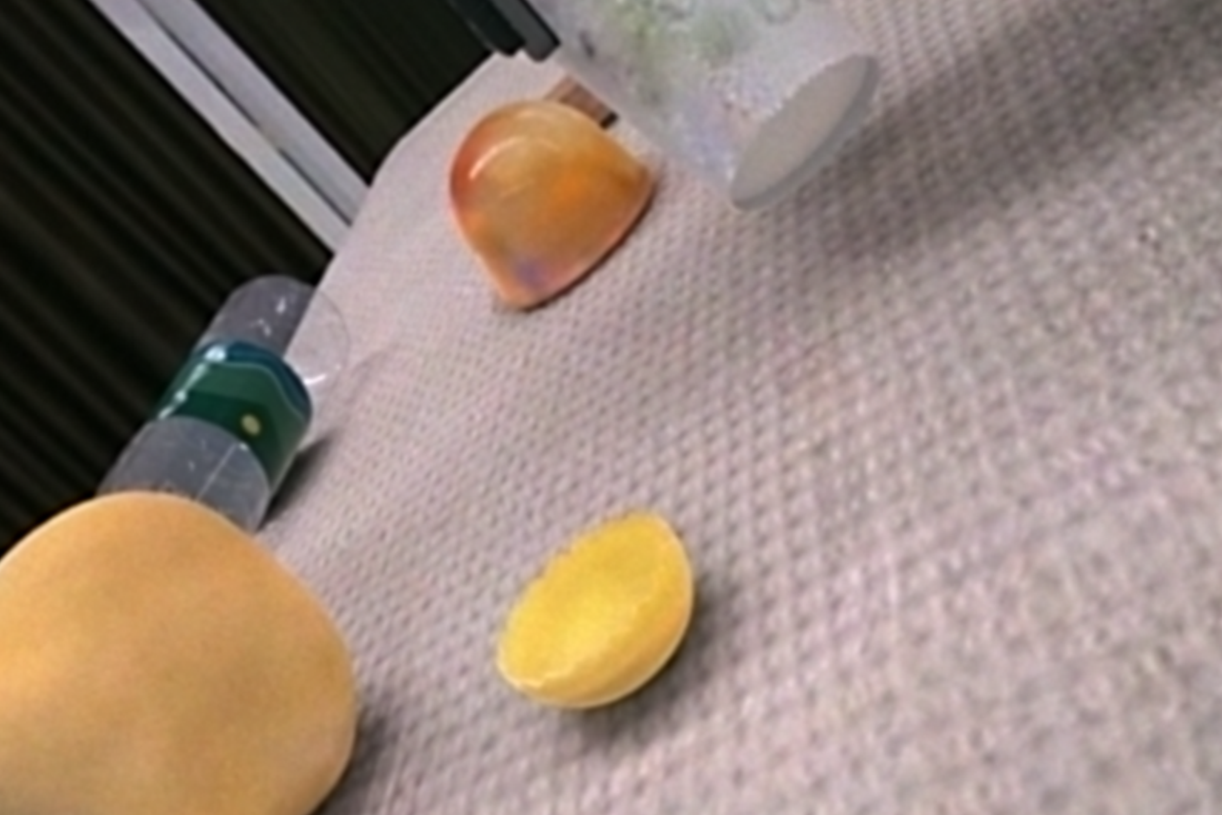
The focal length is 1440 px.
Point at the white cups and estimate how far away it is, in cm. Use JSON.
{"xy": [720, 76], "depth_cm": 36.0}
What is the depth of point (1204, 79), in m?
0.32
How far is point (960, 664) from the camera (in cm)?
24.4
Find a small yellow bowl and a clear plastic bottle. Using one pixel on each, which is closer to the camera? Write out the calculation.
Small yellow bowl: pixel (618, 606), depth ≈ 32.9 cm
Clear plastic bottle: pixel (258, 413), depth ≈ 59.8 cm
Comparison: 32.9 < 59.8
Closer to the camera: small yellow bowl
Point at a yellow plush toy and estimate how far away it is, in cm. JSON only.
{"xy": [151, 630], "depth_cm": 33.4}
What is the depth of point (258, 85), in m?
1.14
